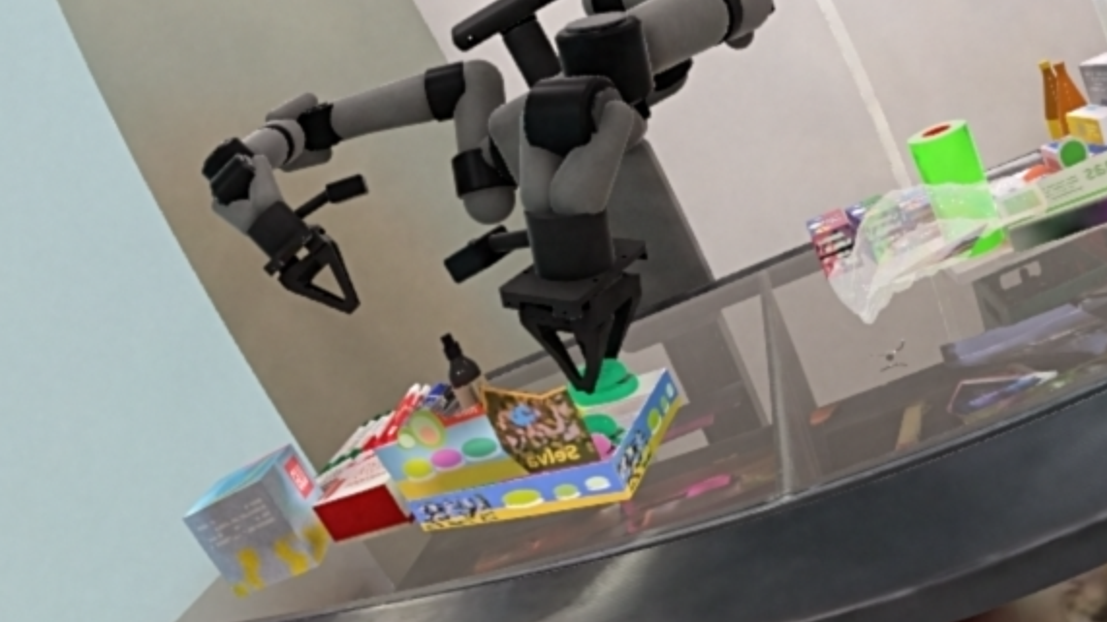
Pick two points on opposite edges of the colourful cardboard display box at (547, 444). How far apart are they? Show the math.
Physical size ~ 21.7 cm
Edges: (385, 469), (666, 427)
Size in the image = sqrt((666 - 385)**2 + (469 - 427)**2) = 284 px
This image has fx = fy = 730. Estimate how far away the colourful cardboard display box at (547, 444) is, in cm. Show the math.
Depth = focal length * physical size / size in the image = 730 * 21.7 / 284 = 55.8 cm
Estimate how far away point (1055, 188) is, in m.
0.413
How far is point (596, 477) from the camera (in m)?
0.463
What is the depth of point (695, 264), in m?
0.993
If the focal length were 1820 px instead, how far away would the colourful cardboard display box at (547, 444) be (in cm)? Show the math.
Depth = focal length * physical size / size in the image = 1820 * 21.7 / 284 = 139.1 cm
